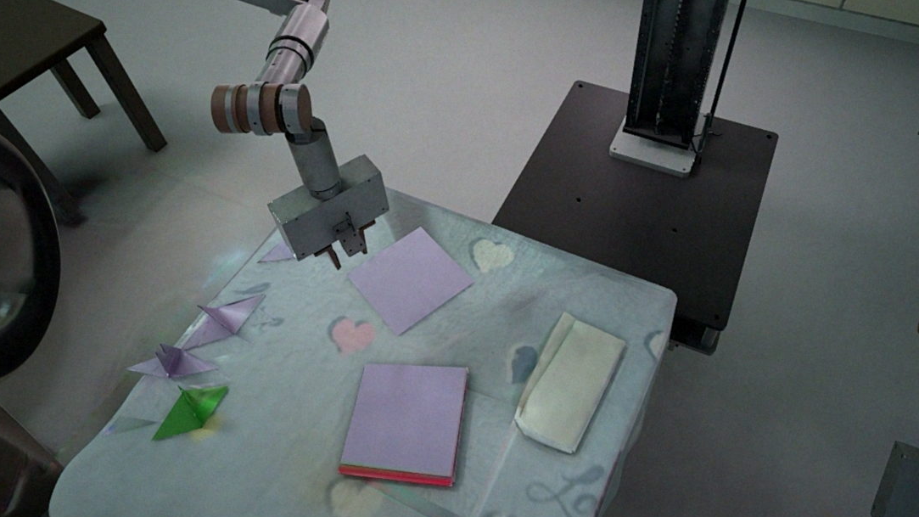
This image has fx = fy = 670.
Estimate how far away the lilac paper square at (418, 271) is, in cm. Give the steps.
Actual size ≈ 14.8 cm
Edges: (371, 304), (445, 253)
Apparent size = √((445 − 371)² + (304 − 253)²) = 90 px
Distance = focal length × actual size / apparent size = 670 × 14.8 / 90 = 110.2 cm
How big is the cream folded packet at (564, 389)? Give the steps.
Actual size ≈ 19.3 cm
Edges: (539, 442), (594, 327)
Apparent size = √((594 − 539)² + (442 − 327)²) = 127 px
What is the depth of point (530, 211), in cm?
132.2
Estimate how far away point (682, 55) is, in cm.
125.1
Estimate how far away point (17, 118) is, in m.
2.10
